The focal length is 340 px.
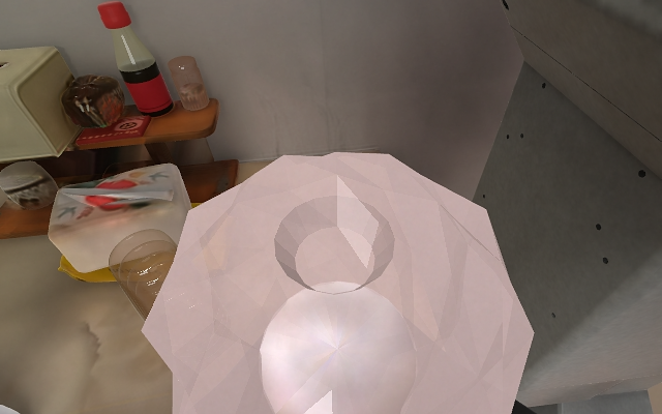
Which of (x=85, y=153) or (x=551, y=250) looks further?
(x=85, y=153)

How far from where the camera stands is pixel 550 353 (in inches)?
11.06

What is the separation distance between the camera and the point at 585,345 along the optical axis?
0.256 meters

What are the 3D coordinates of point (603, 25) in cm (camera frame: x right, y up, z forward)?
(11.1, 7.4, 13.9)

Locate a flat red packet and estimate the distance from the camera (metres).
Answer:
[126, 129], 0.494 metres

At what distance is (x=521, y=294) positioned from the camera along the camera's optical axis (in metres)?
0.313

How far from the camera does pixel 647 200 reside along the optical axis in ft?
0.607

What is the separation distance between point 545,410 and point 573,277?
551 mm

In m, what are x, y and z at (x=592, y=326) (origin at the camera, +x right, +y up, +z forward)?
(0.181, -0.083, 0.237)

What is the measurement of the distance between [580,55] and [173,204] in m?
0.399

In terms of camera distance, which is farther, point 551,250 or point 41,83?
point 41,83

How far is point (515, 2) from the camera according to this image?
0.215 meters

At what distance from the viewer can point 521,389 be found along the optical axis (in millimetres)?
339

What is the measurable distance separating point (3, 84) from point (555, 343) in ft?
2.056

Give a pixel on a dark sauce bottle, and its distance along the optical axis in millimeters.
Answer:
(142,90), 493 millimeters

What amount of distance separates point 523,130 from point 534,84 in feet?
0.123

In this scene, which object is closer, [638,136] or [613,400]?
[638,136]

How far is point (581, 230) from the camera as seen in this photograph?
0.765 feet

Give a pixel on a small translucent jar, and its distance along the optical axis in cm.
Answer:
[187,88], 50.8 cm

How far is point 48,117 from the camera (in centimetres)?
45.1
